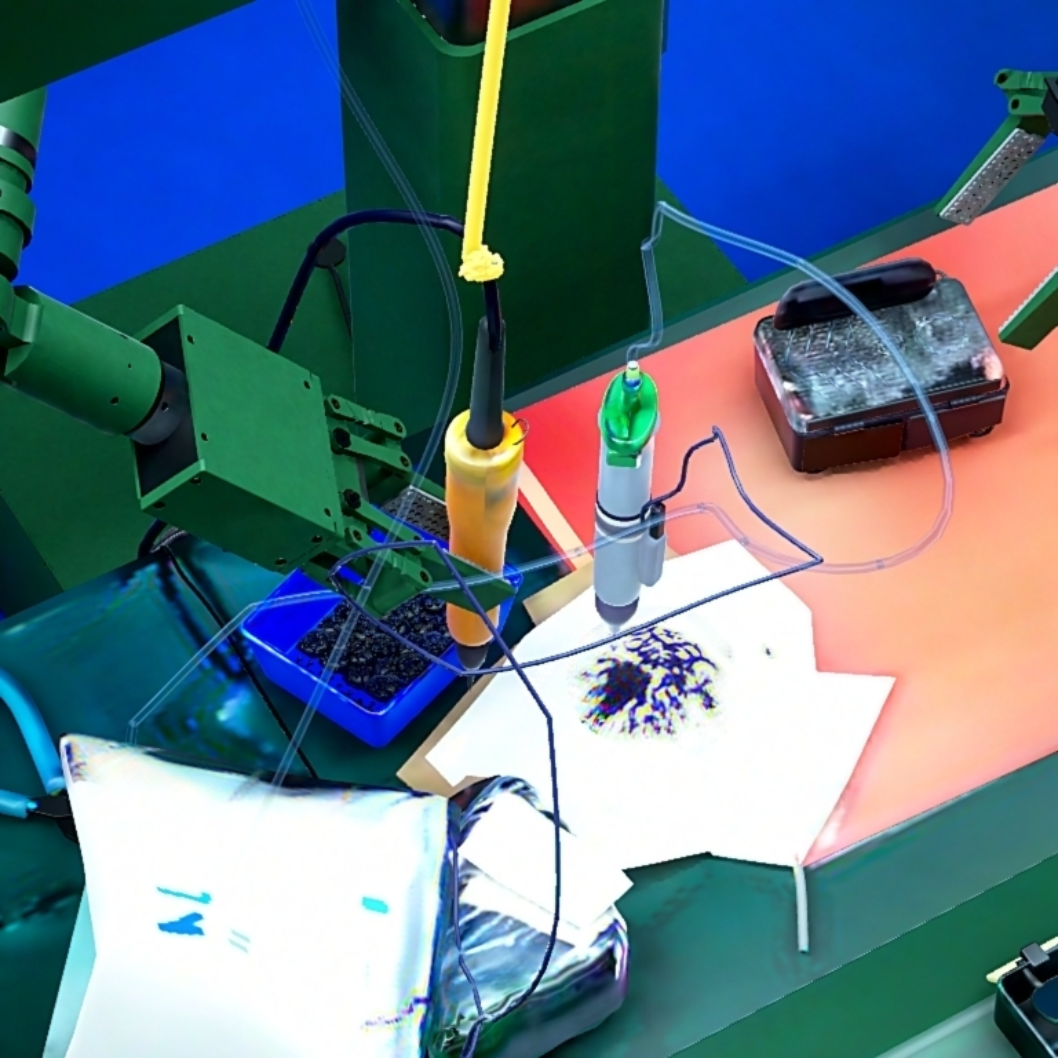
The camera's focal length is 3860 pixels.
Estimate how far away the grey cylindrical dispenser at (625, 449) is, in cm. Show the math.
Real size ≈ 2.4 cm
Endpoints: (600, 449), (652, 451)
Size in pixels = √((652 − 600)² + (451 − 449)²) = 52 px
Distance = focal length × real size / size in pixels = 3860 × 2.4 / 52 = 178.2 cm
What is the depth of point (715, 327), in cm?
214.6
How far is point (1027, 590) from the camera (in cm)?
203.2
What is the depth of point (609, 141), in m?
2.224
